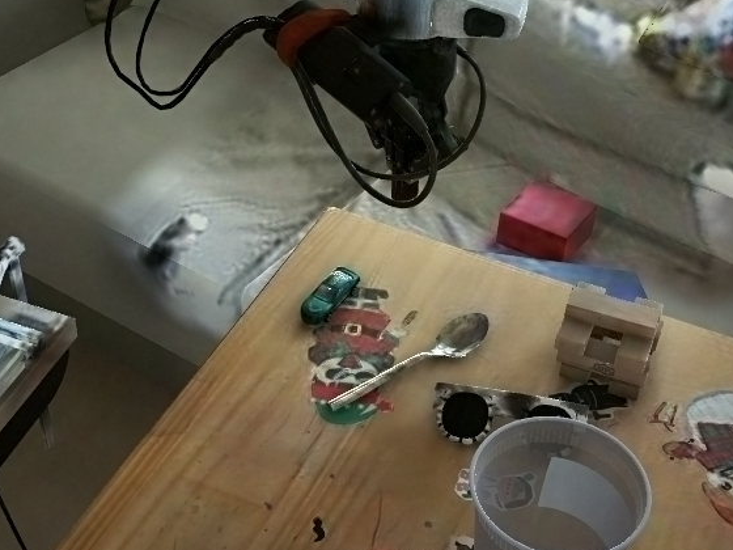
In this photo, does the translucent plastic bucket at [570, 503] lie less than 87 inches from the point the shot was taken from?
=> yes
Estimate the camera's range to the red box at [543, 212]. No need to be exact.
=> around 83 inches
What's the z-distance of the green toy car at [326, 292] from the camera? No need to be exact.
=> around 45 inches
In this picture, how far from the camera is the metal spoon at [458, 335]? No need to be exact.
=> around 44 inches
How far do you reckon the metal spoon at [458, 335] is from the translucent plastic bucket at [570, 503]? No need to be exact.
=> around 10 inches
How far does the point at [361, 401] lie from the point of view of this shot? No need to be exact.
=> around 42 inches
